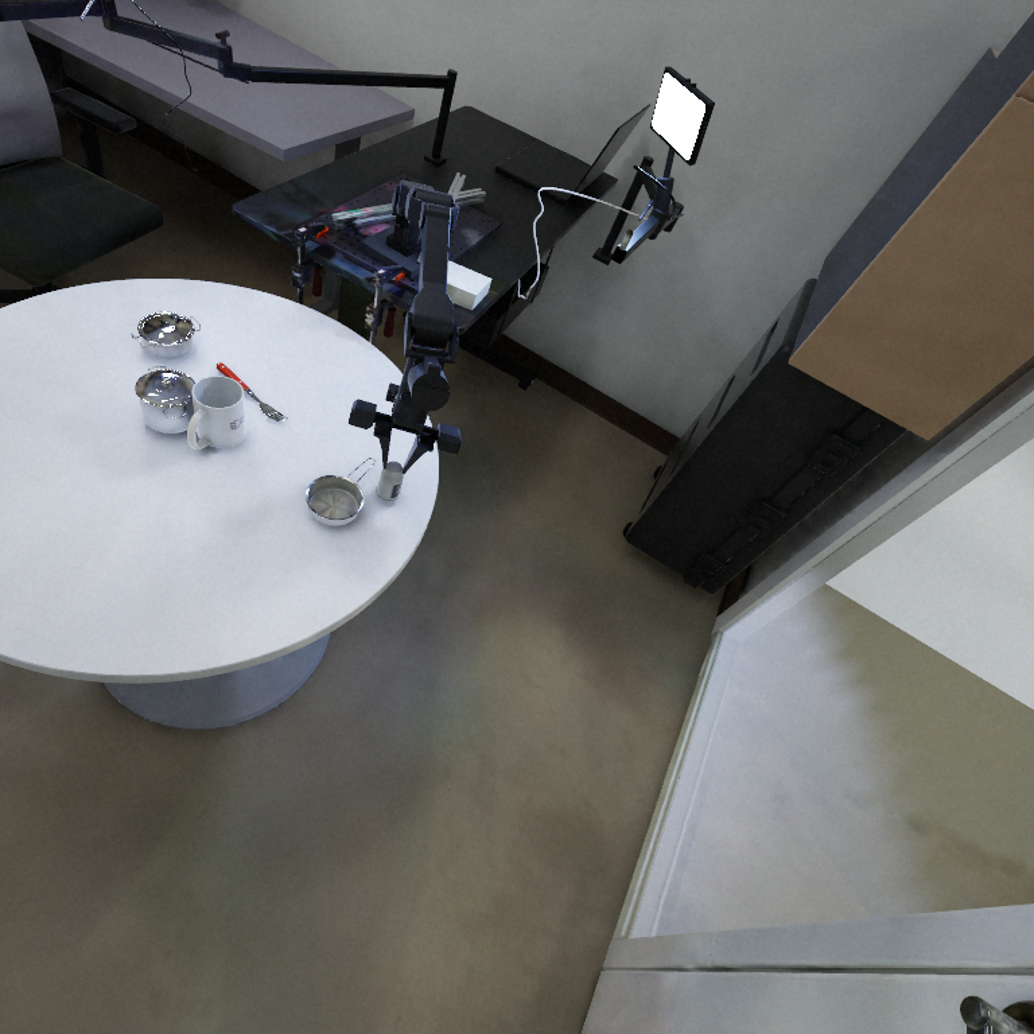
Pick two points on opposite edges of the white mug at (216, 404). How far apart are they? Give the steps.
Actual size ≈ 12.5 cm
Endpoints: (216, 375), (216, 448)
Size in pixels = 448 - 375 = 73 px
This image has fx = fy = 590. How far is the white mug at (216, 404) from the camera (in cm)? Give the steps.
Distance from the camera = focal length × actual size / size in pixels = 590 × 12.5 / 73 = 101.0 cm
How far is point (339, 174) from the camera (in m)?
1.53
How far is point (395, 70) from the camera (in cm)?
214.9
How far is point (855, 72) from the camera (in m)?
1.56
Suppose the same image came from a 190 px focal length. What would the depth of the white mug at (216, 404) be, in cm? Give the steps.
Distance from the camera = focal length × actual size / size in pixels = 190 × 12.5 / 73 = 32.5 cm
